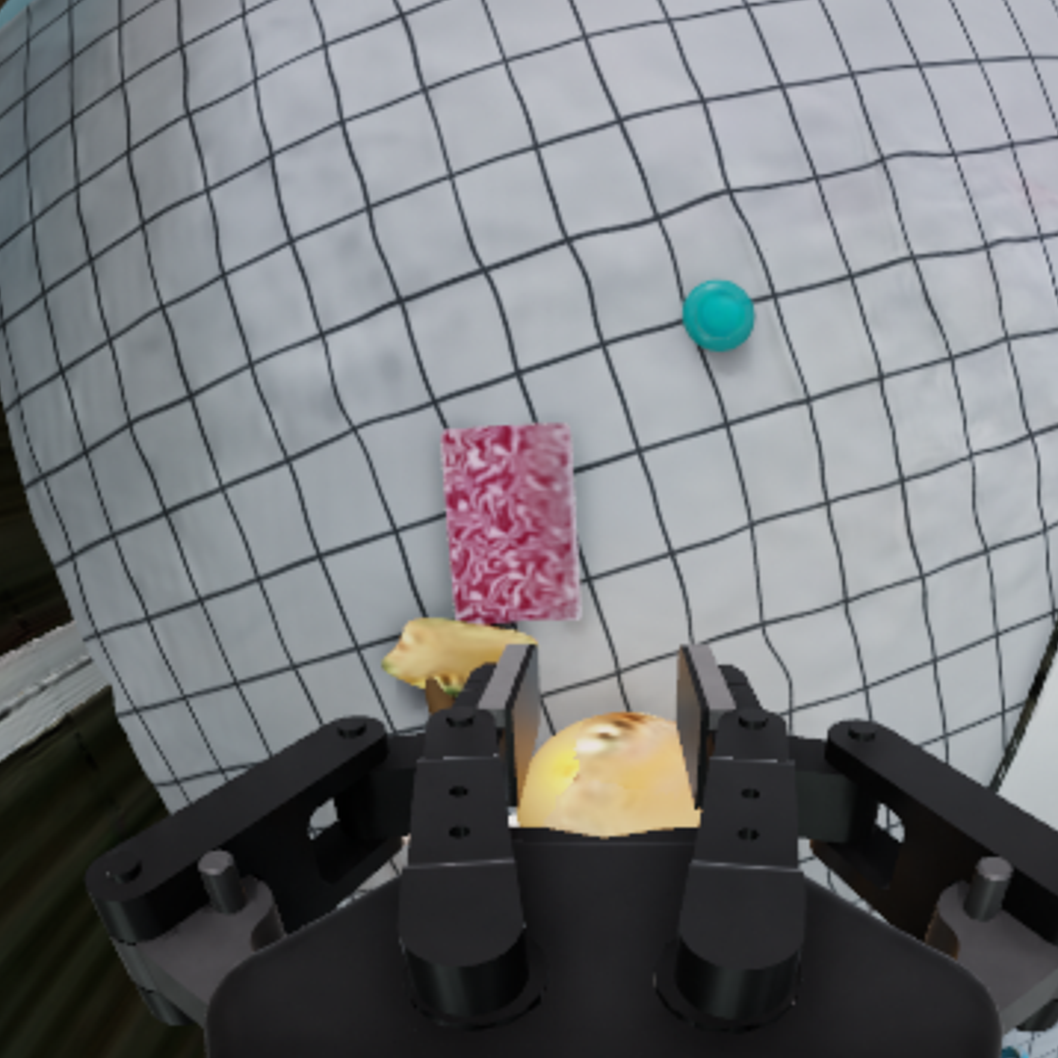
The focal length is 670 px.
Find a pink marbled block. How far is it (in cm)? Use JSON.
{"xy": [506, 542], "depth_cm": 28.9}
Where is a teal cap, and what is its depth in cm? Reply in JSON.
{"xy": [731, 317], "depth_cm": 26.3}
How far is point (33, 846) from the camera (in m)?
0.279
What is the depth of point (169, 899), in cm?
6.2
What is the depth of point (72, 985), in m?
0.255
